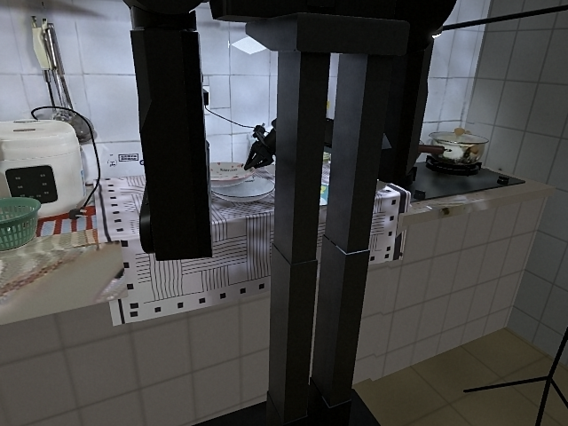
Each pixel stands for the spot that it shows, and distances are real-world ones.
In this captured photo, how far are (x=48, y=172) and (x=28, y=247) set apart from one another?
0.188 meters

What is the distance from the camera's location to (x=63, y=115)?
1.090 m

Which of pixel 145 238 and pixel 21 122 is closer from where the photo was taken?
pixel 145 238

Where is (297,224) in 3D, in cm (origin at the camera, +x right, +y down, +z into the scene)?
(1.9, 1.7, 53.1)

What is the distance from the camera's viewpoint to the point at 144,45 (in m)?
0.472

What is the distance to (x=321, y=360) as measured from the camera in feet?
2.349

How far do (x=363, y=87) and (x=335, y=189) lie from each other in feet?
0.538

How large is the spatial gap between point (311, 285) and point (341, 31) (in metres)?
0.352

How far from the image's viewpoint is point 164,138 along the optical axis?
0.514 metres

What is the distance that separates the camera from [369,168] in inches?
21.43

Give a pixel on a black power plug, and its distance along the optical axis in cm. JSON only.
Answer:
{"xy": [74, 215], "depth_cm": 94.3}

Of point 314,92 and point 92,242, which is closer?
point 314,92

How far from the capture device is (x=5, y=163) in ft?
2.779

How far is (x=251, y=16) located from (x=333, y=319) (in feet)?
1.588

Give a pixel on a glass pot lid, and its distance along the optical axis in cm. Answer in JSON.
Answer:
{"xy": [453, 136], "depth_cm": 166.4}

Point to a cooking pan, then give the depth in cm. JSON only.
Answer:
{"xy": [427, 149], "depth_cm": 130.8}

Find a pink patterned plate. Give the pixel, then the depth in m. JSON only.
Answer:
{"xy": [224, 177], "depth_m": 1.088}

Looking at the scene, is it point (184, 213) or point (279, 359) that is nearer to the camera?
point (184, 213)

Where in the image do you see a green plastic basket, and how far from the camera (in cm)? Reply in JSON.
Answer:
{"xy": [8, 243], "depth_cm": 78.4}

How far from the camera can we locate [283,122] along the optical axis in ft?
1.687

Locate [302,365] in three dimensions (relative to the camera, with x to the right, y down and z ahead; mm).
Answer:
(31, 257, 637)

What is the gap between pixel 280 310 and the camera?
0.616 meters
